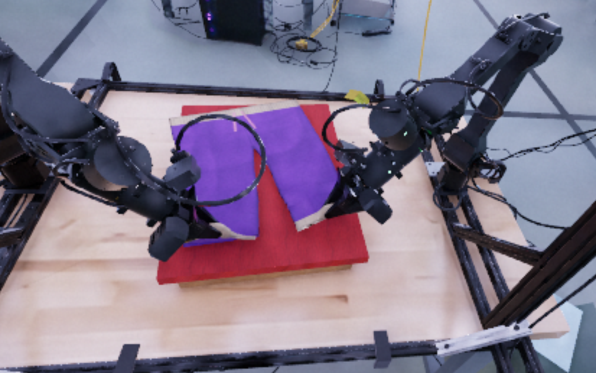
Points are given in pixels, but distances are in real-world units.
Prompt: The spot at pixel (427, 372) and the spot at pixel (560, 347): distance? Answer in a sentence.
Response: The real-world distance between the spot at pixel (427, 372) and the spot at pixel (560, 347) is approximately 62.6 centimeters.

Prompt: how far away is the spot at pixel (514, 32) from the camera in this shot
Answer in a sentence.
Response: Seen from the camera, the spot at pixel (514, 32) lies at a depth of 54.8 centimeters.

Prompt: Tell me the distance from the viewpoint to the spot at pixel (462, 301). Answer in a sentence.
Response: The camera's distance to the spot at pixel (462, 301) comes out to 68.8 centimeters.

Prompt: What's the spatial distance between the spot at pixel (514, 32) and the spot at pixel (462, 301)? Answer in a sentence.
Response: Measured in 3D, the distance from the spot at pixel (514, 32) to the spot at pixel (462, 301) is 49.0 centimeters.

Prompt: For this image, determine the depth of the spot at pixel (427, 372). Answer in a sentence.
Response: The range from the camera to the spot at pixel (427, 372) is 116.4 centimeters.

